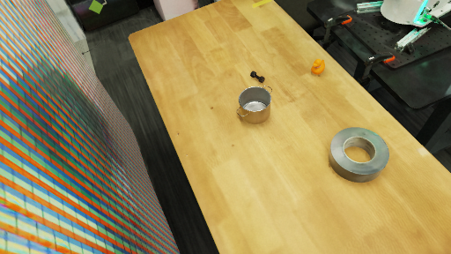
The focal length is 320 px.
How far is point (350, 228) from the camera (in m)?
0.738
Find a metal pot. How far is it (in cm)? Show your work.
Pixel: (249, 97)
Edges: (252, 124), (255, 86)
Apparent size = √((255 - 252)² + (124 - 86)²) = 38 px
True size ≈ 11.4 cm
Depth = focal length × true size / apparent size = 320 × 11.4 / 38 = 96.0 cm
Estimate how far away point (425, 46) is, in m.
1.016
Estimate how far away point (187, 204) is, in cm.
160.9
